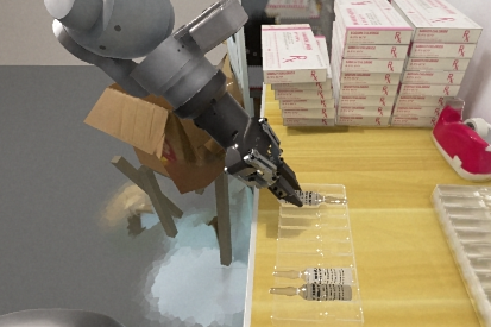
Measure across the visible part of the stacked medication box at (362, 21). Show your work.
Physical span ≈ 12.0 cm
Endpoints: (337, 21), (406, 21)
Span in pixels = 406 - 337 = 69 px
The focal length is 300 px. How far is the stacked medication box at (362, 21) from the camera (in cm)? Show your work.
Depth = focal length * physical span / span in pixels = 300 * 12.0 / 69 = 52.2 cm
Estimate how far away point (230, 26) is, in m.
0.250
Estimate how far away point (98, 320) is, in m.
0.789
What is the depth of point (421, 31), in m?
0.488
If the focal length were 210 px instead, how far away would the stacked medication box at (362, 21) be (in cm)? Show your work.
Depth = focal length * physical span / span in pixels = 210 * 12.0 / 69 = 36.5 cm
